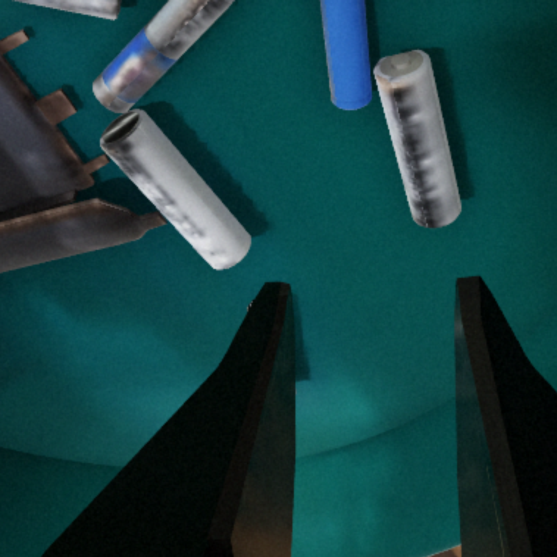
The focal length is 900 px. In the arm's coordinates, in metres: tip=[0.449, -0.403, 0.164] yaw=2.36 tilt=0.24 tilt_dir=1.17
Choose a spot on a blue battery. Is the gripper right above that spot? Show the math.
Blue battery: at (351, 94)
Going straight down, the gripper lands at: (350, 105)
Gap right in the image ≈ 0.000 m
Gap up in the image ≈ 0.006 m
Image right, in the arm's axes = (cos(yaw), sin(yaw)) = (cos(2.36), sin(2.36)) = (-0.710, 0.704)
Image up, in the arm's axes = (-sin(yaw), cos(yaw)) = (-0.704, -0.710)
Move = gap right × image right + gap up × image up = 0.000 × (-0.710, 0.704) + 0.006 × (-0.704, -0.710) = (-0.004, -0.004) m
New position = tip + move = (0.449, -0.403) + (-0.004, -0.004) = (0.445, -0.407) m
Length of the move = √((-0.004)² + (-0.004)²) = 0.006 m
Lined up (within 0.02 m)? 0.006 < 0.02, so yes
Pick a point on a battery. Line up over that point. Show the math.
Battery: at (410, 71)
Going straight down, the gripper lands at: (350, 105)
Gap right in the image ≈ 0.014 m
Gap up in the image ≈ 0.011 m
Image right, in the arm's axes = (cos(yaw), sin(yaw)) = (cos(2.36), sin(2.36)) = (-0.710, 0.704)
Image up, in the arm's axes = (-sin(yaw), cos(yaw)) = (-0.704, -0.710)
Move = gap right × image right + gap up × image up = 0.014 × (-0.710, 0.704) + 0.011 × (-0.704, -0.710) = (-0.018, 0.002) m
New position = tip + move = (0.449, -0.403) + (-0.018, 0.002) = (0.431, -0.401) m
Length of the move = √((-0.018)² + 0.002²) = 0.018 m
Already lined up (within 0.02 m)? 0.018 < 0.02, so yes
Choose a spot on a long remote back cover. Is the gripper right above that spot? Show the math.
Long remote back cover: at (78, 232)
Going straight down, the gripper lands at: (350, 105)
Gap right in the image ≈ -0.076 m
Gap up in the image ≈ -0.034 m
Image right, in the arm's axes = (cos(yaw), sin(yaw)) = (cos(2.36), sin(2.36)) = (-0.710, 0.704)
Image up, in the arm's axes = (-sin(yaw), cos(yaw)) = (-0.704, -0.710)
Move = gap right × image right + gap up × image up = -0.076 × (-0.710, 0.704) + (-0.034) × (-0.704, -0.710) = (0.078, -0.029) m
New position = tip + move = (0.449, -0.403) + (0.078, -0.029) = (0.527, -0.432) m
Length of the move = √(0.078² + (-0.029)²) = 0.083 m
Lined up (within 0.02 m)? 0.083 ≥ 0.02, so no
